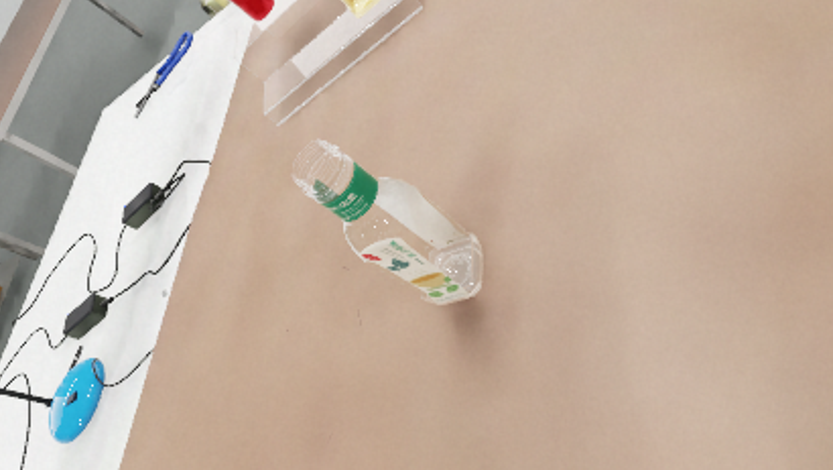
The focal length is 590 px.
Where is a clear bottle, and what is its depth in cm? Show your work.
Pixel: (413, 226)
Edges: (359, 257), (417, 187)
Span in pixels = √((417 - 359)² + (257 - 187)²) = 91 px
Real span ≈ 7.5 cm
Depth = focal length · real span / span in pixels = 590 · 7.5 / 91 = 48.6 cm
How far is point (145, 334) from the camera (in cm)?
94.1
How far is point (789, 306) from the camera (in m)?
0.379
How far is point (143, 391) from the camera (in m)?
0.846
